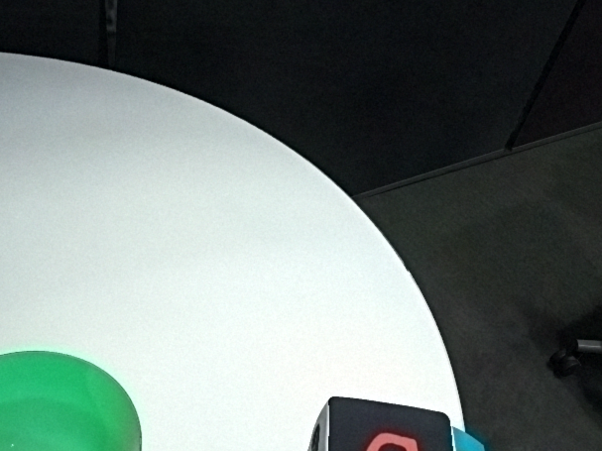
**Question:** Depth estimate for the point at (173, 57), please. Give it in m. A rough figure will do.
**Answer:** 1.3 m

**Question:** Say the depth of the point at (167, 70). Give it in m. A rough figure will do.
**Answer:** 1.3 m

**Question:** What depth does the camera see the point at (486, 30) at, in m? A rough figure will do.
**Answer:** 1.8 m

**Question:** From the camera's point of view, is the point at (109, 46) or the point at (199, 225) farther away?
**Answer:** the point at (109, 46)

**Question:** Which is closer to the camera if you compare the point at (148, 129) and the point at (113, 57)?
**Answer:** the point at (148, 129)

